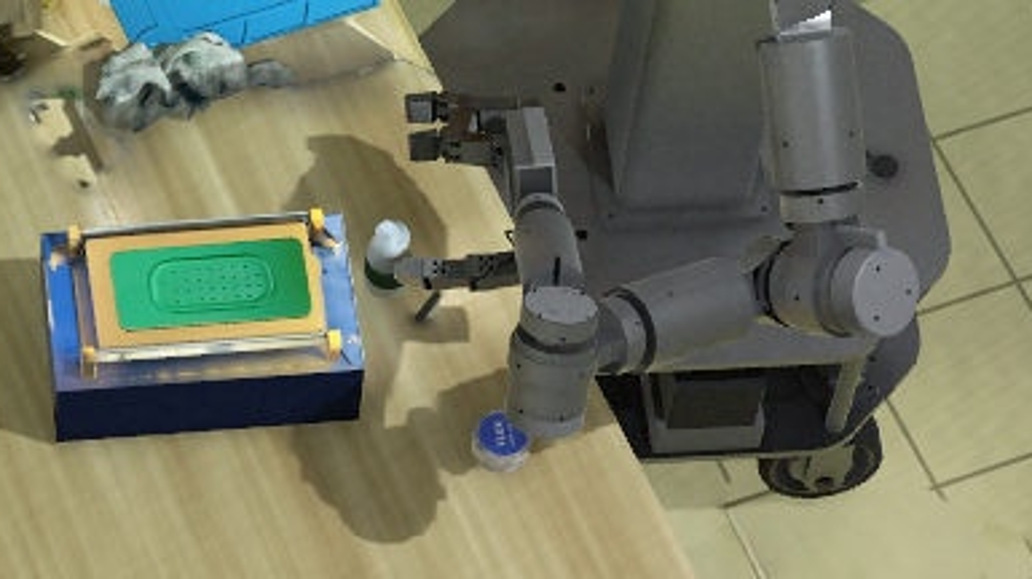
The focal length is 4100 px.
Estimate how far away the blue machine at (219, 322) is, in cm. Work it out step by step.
Real size ≈ 26.6 cm
Edges: (46, 335), (356, 312)
Size in pixels = sqrt((356 - 46)^2 + (335 - 312)^2) = 311 px
Depth = focal length * real size / size in pixels = 4100 * 26.6 / 311 = 350.7 cm
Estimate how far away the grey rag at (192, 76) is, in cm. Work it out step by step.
Real size ≈ 6.9 cm
Edges: (183, 40), (202, 112)
Size in pixels = sqrt((202 - 183)^2 + (112 - 40)^2) = 74 px
Depth = focal length * real size / size in pixels = 4100 * 6.9 / 74 = 382.3 cm
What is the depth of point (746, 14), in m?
3.947
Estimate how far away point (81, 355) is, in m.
3.456
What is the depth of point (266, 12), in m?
3.804
